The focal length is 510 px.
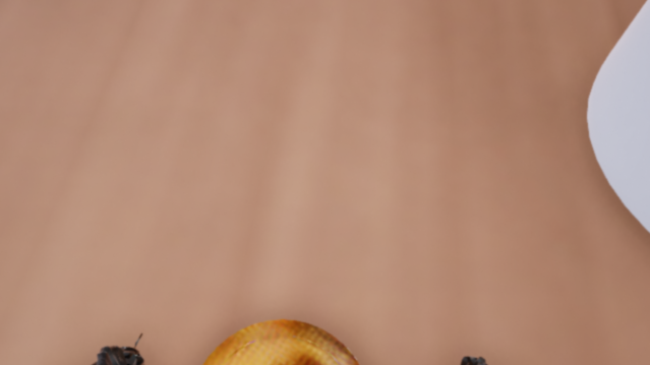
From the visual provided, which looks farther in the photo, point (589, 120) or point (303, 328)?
point (589, 120)

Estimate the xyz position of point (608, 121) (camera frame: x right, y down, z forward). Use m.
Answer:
(0.069, -0.015, 0.126)

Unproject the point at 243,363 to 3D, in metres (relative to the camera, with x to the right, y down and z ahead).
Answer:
(-0.014, 0.031, 0.088)

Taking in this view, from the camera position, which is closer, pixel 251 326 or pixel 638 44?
pixel 251 326

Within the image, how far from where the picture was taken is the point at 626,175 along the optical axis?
12.1 centimetres

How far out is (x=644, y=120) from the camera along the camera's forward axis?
0.371 ft

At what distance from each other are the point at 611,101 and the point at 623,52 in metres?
0.01

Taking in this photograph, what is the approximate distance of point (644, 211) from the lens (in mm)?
119

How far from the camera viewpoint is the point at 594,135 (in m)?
0.13

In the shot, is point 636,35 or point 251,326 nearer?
point 251,326

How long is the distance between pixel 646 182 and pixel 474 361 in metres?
0.06

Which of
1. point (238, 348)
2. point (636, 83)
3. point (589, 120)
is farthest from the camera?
point (589, 120)

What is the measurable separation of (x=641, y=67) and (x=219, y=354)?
107mm

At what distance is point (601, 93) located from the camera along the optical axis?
0.430 ft

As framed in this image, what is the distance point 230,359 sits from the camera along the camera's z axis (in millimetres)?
88

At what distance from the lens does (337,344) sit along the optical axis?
0.09 metres

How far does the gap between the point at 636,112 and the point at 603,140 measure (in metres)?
0.01

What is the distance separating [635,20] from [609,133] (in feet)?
0.09

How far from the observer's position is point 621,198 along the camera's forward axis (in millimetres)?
125

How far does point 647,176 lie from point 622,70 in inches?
1.03

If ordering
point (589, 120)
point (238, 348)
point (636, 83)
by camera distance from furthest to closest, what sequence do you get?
point (589, 120)
point (636, 83)
point (238, 348)

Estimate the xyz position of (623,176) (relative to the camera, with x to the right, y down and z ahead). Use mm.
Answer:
(70, -1, 122)

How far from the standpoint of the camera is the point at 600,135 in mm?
129
